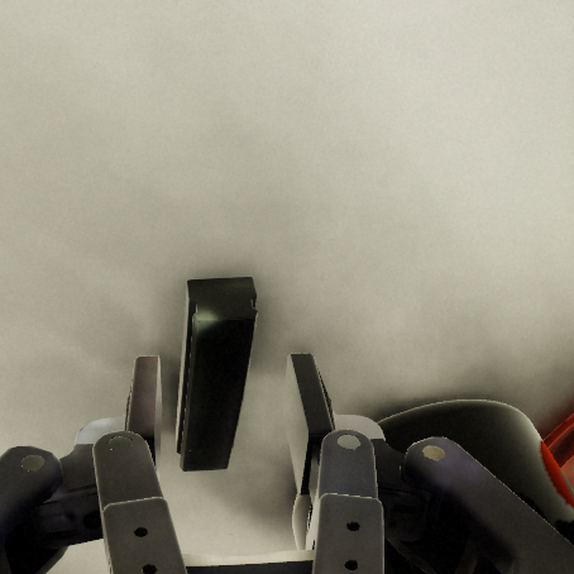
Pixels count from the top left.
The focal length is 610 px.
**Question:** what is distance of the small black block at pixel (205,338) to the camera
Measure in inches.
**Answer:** 6.1

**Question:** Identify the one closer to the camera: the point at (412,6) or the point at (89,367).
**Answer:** point at (412,6)

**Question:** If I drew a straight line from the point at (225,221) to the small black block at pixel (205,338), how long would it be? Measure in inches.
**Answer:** 1.2

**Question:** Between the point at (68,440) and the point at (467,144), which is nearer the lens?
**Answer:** point at (467,144)

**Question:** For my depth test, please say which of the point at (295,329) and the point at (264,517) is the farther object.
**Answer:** point at (264,517)

